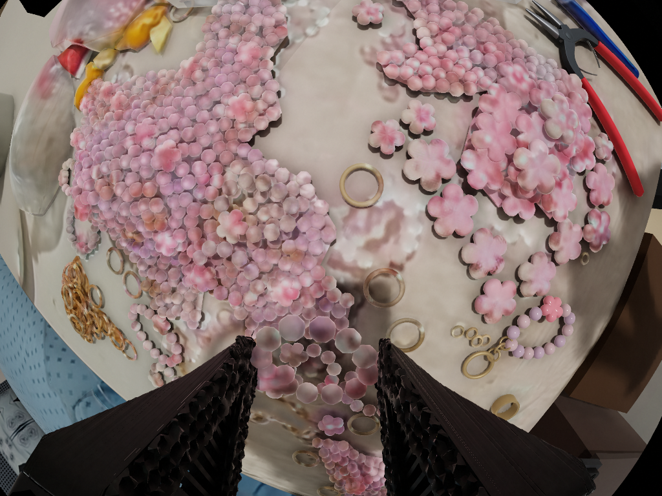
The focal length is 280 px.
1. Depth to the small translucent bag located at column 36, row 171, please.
The small translucent bag located at column 36, row 171 has a depth from the camera of 5.8 inches.
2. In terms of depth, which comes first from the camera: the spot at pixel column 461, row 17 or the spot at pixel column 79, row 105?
Of the spot at pixel column 461, row 17 and the spot at pixel column 79, row 105, the camera is closer to the spot at pixel column 461, row 17.
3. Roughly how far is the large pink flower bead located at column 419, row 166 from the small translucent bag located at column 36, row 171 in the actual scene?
Taking depth into account, the large pink flower bead located at column 419, row 166 and the small translucent bag located at column 36, row 171 are 12.3 inches apart.
